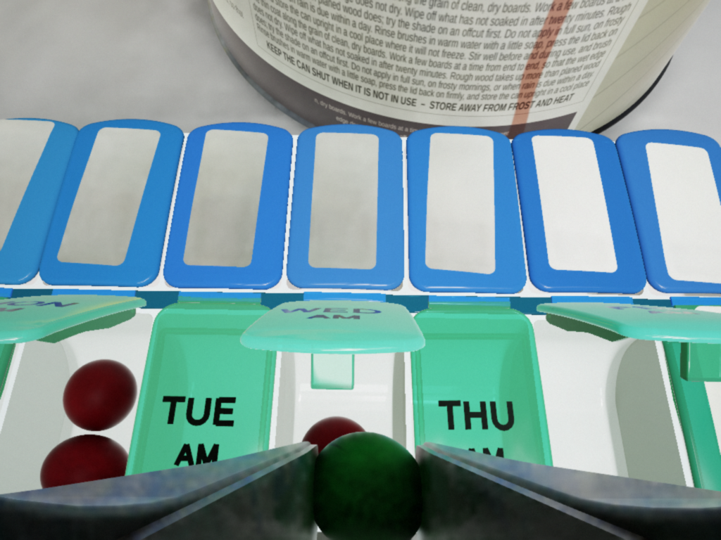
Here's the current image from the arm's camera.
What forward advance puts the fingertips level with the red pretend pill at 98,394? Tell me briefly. Approx. 28 mm.
